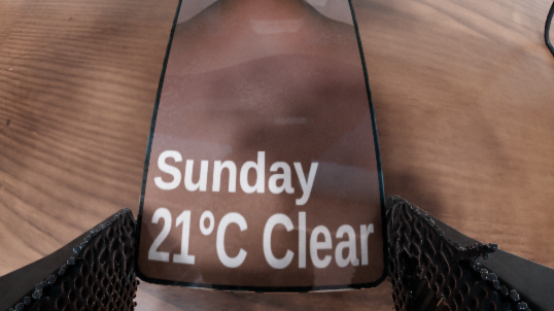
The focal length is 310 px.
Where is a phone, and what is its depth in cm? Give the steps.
Location: (283, 114)
Edges: (152, 117), (374, 117)
Size in pixels = 374 − 152 = 222 px
True size ≈ 7.7 cm
Depth = focal length × true size ÷ size in pixels = 310 × 7.7 ÷ 222 = 10.8 cm
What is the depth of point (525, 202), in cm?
12.2
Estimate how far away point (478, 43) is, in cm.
16.4
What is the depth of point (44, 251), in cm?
11.6
